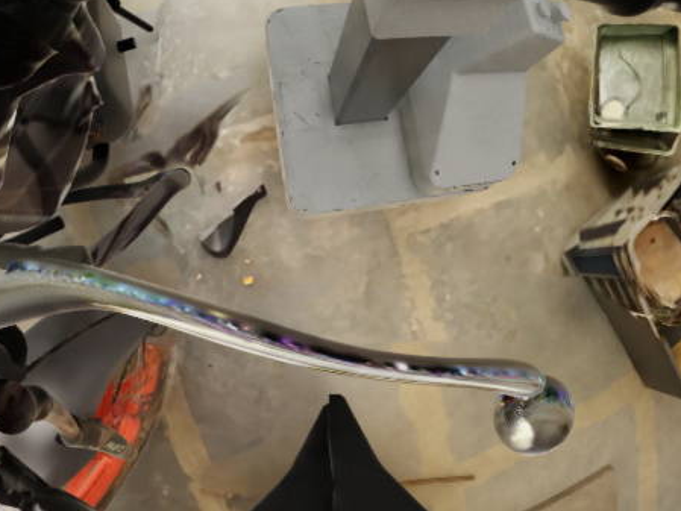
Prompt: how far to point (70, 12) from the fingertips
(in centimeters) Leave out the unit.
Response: 11.1

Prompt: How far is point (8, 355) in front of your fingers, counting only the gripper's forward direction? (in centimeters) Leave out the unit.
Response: 18.9

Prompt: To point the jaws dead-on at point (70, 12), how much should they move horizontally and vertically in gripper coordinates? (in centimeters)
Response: left 6.0, then up 9.2

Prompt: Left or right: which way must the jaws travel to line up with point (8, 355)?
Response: left

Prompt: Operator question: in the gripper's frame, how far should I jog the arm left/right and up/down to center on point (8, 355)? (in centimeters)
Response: left 28.7, then down 15.6

